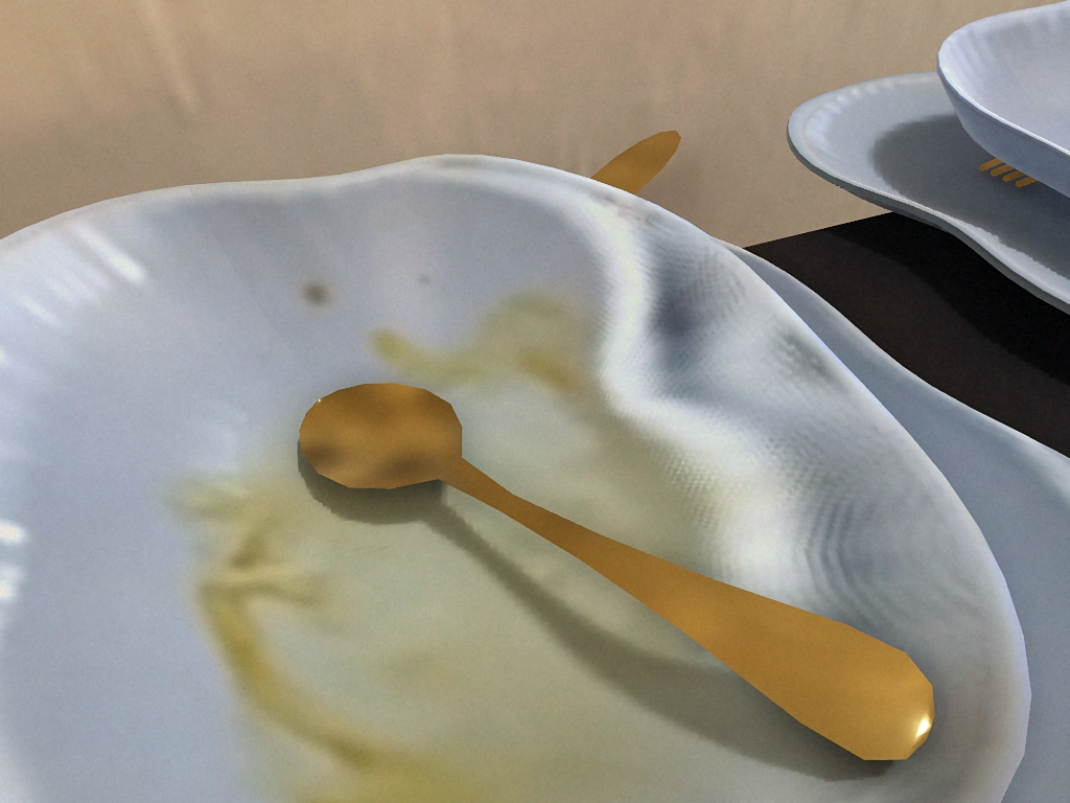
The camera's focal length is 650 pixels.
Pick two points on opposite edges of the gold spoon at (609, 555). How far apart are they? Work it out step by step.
Actual size ≈ 13.8 cm
Endpoints: (316, 402), (931, 724)
Size in the image = √((931 - 316)² + (724 - 402)²) = 694 px
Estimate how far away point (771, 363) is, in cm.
14.4
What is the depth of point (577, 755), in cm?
10.6
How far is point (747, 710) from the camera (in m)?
0.107
